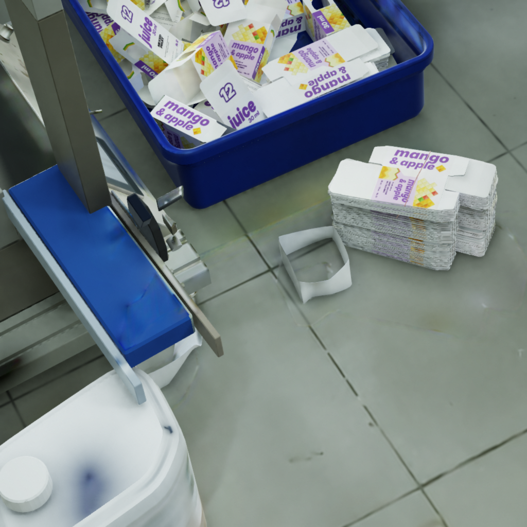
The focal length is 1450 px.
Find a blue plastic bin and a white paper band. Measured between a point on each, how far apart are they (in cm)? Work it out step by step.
Blue plastic bin: at (399, 92), depth ≈ 210.6 cm
White paper band: at (303, 291), depth ≈ 196.9 cm
Offset in the image plane ≈ 31.8 cm
Depth offset = 210.6 - 196.9 = 13.7 cm
Total distance = sqrt(offset in the image plane^2 + depth offset^2) = sqrt(31.8^2 + 13.7^2) = 34.6 cm
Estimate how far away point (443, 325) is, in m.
1.95
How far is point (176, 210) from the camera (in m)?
2.11
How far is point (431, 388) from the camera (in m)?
1.89
